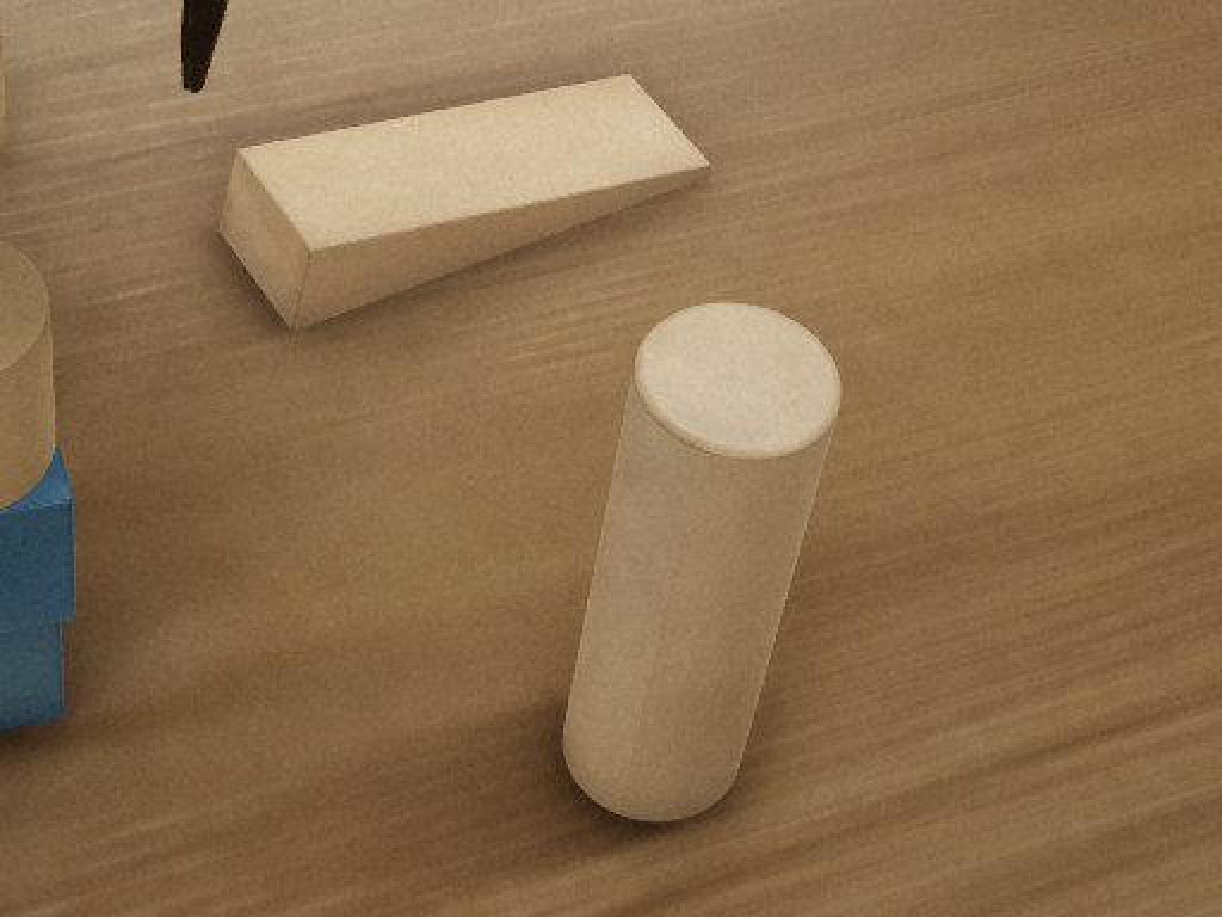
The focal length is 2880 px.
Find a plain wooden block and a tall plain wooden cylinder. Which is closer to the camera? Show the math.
Plain wooden block: pixel (347, 197), depth ≈ 52.0 cm
Tall plain wooden cylinder: pixel (674, 490), depth ≈ 40.2 cm
Compare the depths: 40.2 < 52.0
Closer: tall plain wooden cylinder
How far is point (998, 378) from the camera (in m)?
0.534
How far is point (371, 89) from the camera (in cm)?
56.4
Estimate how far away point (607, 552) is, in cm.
42.5
